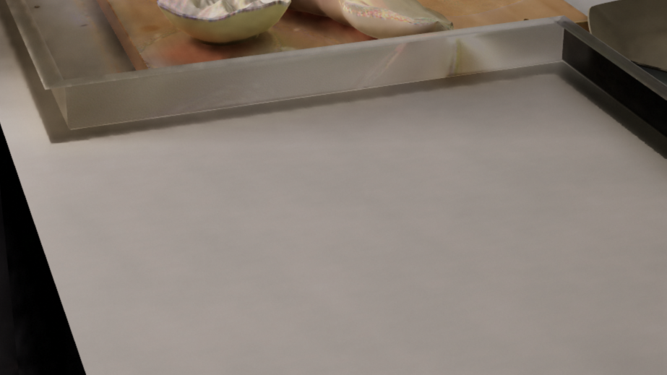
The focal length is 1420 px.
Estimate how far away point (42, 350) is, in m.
1.603
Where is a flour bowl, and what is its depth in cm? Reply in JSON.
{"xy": [227, 25], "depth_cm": 117.3}
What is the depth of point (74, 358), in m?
1.322
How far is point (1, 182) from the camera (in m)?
1.847
